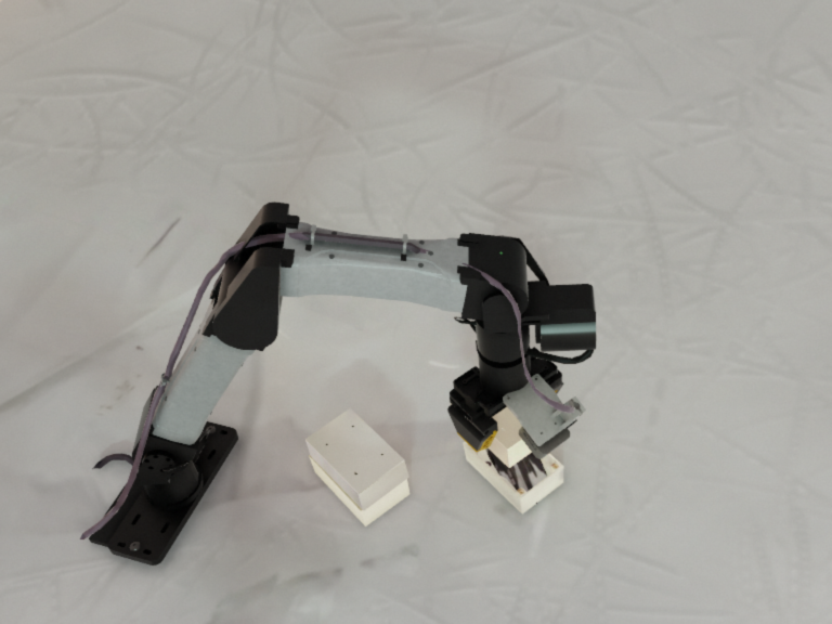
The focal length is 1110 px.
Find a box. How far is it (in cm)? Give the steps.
Pixel: (368, 459)
Endpoints: (324, 425), (389, 491)
Apparent size = sqrt((389 - 324)^2 + (491 - 425)^2) = 93 px
True size ≈ 11.5 cm
Depth = focal length * true size / apparent size = 1110 * 11.5 / 93 = 137.3 cm
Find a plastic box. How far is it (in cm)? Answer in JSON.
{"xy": [368, 518], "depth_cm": 132.6}
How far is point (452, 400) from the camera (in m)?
1.251
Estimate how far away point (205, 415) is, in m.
1.227
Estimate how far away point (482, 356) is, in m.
1.201
